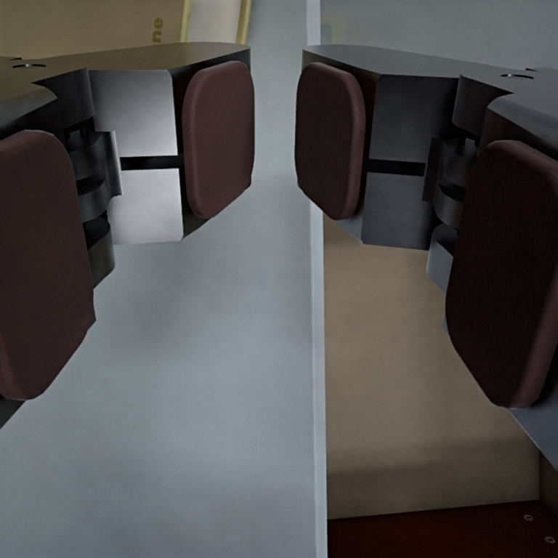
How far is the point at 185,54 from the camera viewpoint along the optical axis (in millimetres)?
113

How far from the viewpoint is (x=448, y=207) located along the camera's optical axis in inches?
3.65

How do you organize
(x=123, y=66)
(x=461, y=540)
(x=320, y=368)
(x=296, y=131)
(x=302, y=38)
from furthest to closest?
(x=461, y=540) > (x=320, y=368) > (x=302, y=38) > (x=296, y=131) > (x=123, y=66)

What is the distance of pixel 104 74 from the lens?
0.09m

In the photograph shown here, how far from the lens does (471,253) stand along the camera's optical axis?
0.07 metres

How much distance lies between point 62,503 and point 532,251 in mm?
266

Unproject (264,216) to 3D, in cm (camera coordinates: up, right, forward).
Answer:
(2.3, -0.6, 20.2)

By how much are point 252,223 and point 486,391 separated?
145mm

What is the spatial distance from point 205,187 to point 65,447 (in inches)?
7.65

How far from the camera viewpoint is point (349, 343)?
1.570 ft

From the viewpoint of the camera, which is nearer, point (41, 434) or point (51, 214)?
point (51, 214)

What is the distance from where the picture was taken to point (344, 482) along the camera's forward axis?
0.49 metres

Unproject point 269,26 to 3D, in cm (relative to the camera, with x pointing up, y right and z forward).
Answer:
(8.9, -0.3, 19.0)

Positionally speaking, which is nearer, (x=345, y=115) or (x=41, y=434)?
(x=345, y=115)

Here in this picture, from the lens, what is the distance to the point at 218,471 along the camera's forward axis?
0.743ft

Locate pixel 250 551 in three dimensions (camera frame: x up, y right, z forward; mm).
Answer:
(-114, -12, 227)

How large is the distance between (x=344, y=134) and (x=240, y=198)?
4.08 inches

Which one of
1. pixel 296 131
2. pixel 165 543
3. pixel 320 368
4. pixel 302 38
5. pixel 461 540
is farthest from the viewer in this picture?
pixel 461 540

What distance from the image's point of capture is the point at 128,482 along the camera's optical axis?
0.800ft

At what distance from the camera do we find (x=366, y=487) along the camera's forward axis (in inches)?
19.51

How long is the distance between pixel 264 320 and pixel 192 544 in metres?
0.11

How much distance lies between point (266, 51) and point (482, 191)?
0.482 feet

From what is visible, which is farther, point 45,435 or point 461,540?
point 461,540
